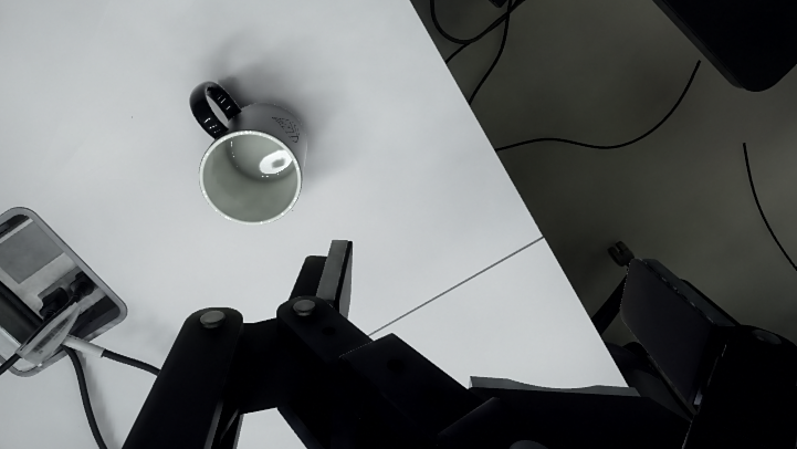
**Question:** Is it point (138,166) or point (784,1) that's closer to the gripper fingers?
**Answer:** point (784,1)

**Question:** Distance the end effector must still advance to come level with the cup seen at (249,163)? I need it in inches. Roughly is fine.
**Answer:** 12 inches

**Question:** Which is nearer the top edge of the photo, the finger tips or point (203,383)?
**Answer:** the finger tips

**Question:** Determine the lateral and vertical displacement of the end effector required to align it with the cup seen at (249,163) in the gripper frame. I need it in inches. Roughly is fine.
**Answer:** 7 inches to the left, 2 inches down

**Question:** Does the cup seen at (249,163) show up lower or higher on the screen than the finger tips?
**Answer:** higher

